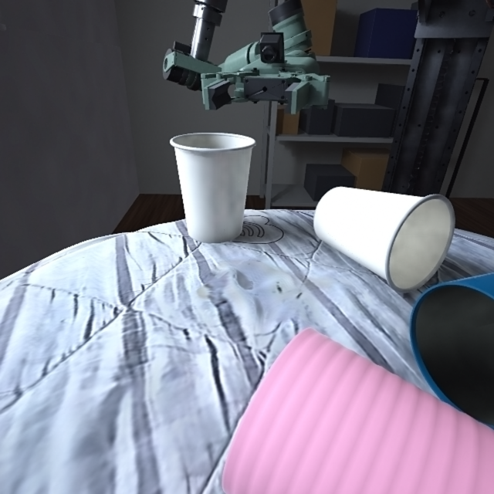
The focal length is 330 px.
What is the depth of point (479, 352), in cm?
18.0
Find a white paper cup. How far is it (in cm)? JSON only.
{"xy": [392, 235], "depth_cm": 20.7}
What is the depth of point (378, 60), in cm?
179.2
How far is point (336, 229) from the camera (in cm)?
25.6
